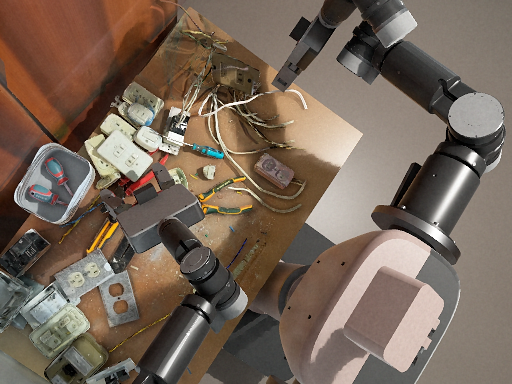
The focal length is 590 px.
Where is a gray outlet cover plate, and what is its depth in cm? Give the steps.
Pixel: (85, 276)
Edge pixels: (62, 288), (106, 261)
Size in pixels = sqrt((106 - 62)^2 + (288 - 261)^2) = 52 px
Physical size: about 11.4 cm
Depth = focal length * physical size / size in pixels = 590 * 11.4 / 52 = 129.3 cm
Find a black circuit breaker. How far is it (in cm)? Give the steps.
Pixel: (13, 259)
Edge pixels: (7, 270), (41, 236)
Size in pixels = sqrt((41 - 7)^2 + (270 - 236)^2) = 48 px
Physical size: about 10.3 cm
Depth = focal length * physical size / size in pixels = 590 * 10.3 / 48 = 126.6 cm
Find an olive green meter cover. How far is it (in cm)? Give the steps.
Pixel: (76, 371)
Edge pixels: (63, 351), (88, 376)
Size in pixels = sqrt((88 - 63)^2 + (376 - 351)^2) = 35 px
Physical size: about 8.0 cm
Depth = focal length * physical size / size in pixels = 590 * 8.0 / 35 = 134.9 cm
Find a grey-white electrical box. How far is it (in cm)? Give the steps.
Pixel: (32, 313)
Edge pixels: (28, 322), (64, 293)
Size in pixels = sqrt((64 - 28)^2 + (322 - 293)^2) = 46 px
Physical size: about 9.9 cm
Depth = focal length * physical size / size in pixels = 590 * 9.9 / 46 = 127.0 cm
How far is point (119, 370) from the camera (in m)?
1.30
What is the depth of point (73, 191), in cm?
137.3
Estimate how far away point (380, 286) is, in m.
0.76
